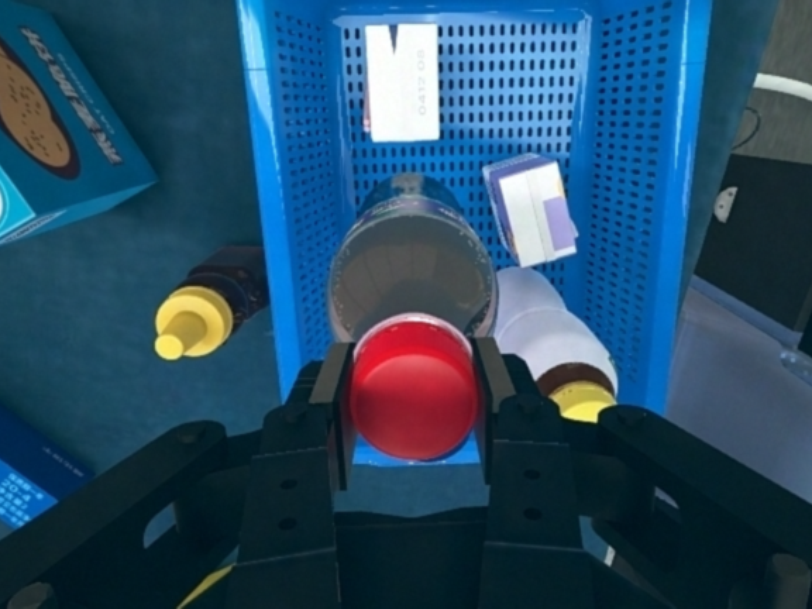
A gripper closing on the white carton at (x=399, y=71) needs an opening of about 4.2 centimeters.
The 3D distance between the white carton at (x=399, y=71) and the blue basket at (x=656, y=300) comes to 21.9 centimeters.
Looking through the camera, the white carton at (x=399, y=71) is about 33.8 centimeters away.
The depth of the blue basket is 39.1 centimeters.
